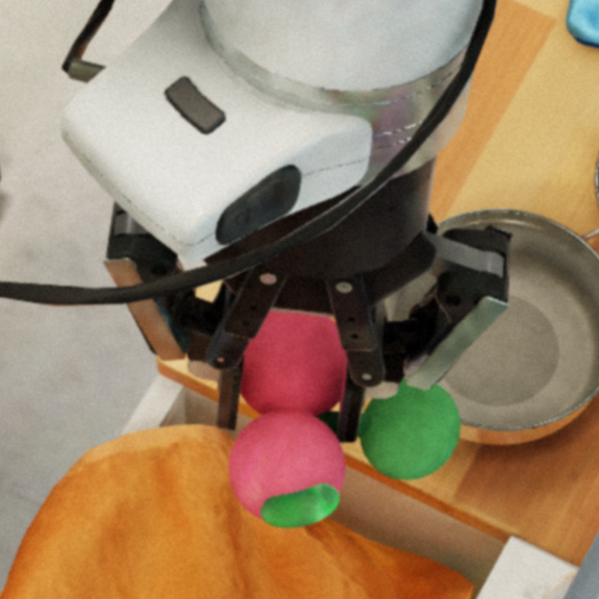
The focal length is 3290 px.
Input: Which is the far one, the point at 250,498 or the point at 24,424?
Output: The point at 24,424
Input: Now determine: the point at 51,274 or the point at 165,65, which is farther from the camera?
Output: The point at 51,274
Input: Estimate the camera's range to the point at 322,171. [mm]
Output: 1003 millimeters
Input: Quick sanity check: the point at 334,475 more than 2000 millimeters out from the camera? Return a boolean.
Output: False
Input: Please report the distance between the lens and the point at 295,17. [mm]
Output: 971 millimeters
